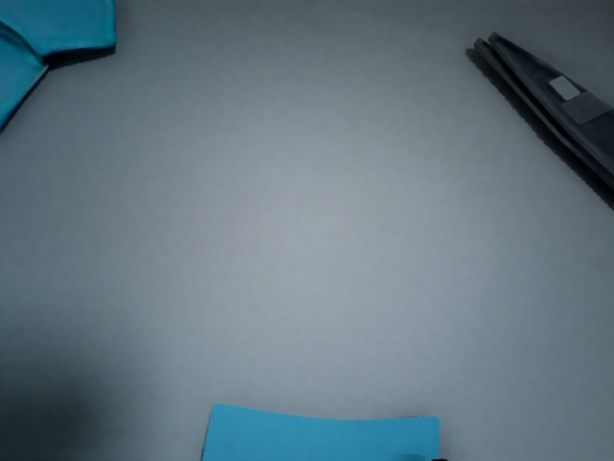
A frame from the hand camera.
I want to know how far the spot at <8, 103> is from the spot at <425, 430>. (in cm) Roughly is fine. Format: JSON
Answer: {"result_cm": 14}
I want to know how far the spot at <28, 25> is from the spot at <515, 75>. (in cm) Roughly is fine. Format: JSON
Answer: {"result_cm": 14}
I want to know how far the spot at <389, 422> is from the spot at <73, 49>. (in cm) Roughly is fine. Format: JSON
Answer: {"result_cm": 13}
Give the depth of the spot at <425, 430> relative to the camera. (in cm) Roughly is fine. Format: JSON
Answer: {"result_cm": 11}
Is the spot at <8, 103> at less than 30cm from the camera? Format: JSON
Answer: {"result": true}
